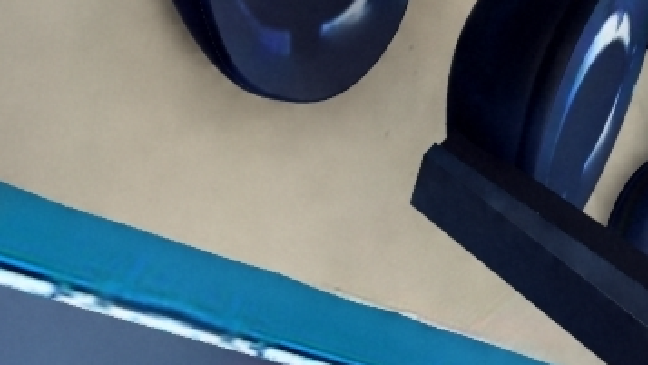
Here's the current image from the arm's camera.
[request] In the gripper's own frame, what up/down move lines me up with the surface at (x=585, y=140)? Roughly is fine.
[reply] Down 6 centimetres.
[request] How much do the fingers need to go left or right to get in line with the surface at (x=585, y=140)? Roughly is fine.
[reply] Right 7 centimetres.
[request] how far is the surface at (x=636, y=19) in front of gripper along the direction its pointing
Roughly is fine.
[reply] About 12 centimetres.
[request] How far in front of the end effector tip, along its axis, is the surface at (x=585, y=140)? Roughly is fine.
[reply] About 12 centimetres.
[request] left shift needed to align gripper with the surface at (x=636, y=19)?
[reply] No.
